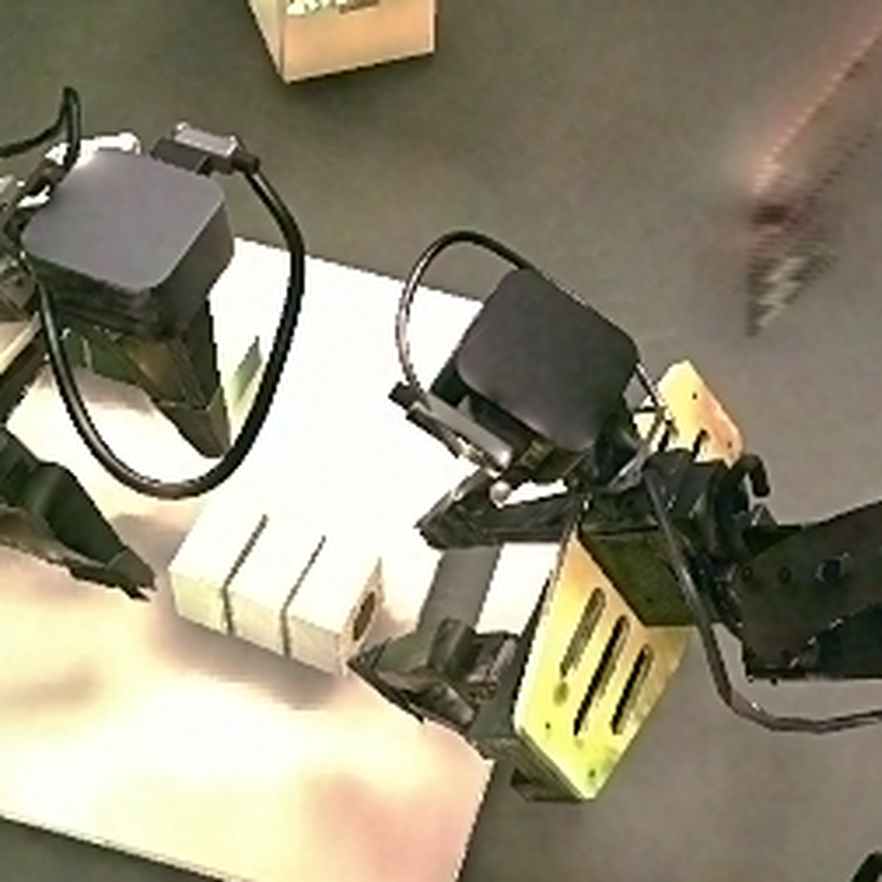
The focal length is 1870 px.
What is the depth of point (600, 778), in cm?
57.1
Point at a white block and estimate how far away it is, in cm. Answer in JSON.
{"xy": [327, 621], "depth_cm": 66.6}
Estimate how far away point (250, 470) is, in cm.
74.0
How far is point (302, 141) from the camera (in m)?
0.845
